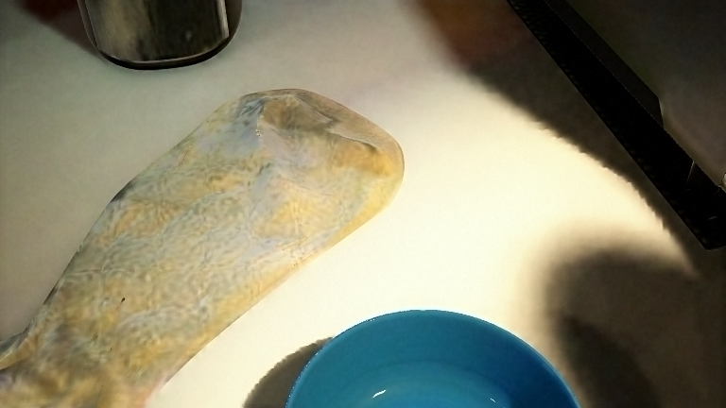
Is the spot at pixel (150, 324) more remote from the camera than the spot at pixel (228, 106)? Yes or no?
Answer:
no
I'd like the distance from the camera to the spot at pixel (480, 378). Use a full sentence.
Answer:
The camera's distance to the spot at pixel (480, 378) comes out to 12.4 inches.
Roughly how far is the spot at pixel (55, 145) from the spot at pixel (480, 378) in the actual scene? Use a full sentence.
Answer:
The spot at pixel (55, 145) and the spot at pixel (480, 378) sit about 11.7 inches from each other.
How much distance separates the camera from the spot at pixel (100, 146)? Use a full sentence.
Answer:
From where the picture was taken, the spot at pixel (100, 146) is about 17.4 inches away.
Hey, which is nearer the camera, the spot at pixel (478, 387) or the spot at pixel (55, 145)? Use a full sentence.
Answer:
When the spot at pixel (478, 387) and the spot at pixel (55, 145) are compared by distance to the camera, the closer is the spot at pixel (478, 387).
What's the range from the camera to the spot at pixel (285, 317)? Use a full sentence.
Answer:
In this image, the depth of the spot at pixel (285, 317) is roughly 13.9 inches.
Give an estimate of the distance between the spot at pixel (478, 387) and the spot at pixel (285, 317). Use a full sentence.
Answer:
From the spot at pixel (478, 387) to the spot at pixel (285, 317) it is 4.0 inches.
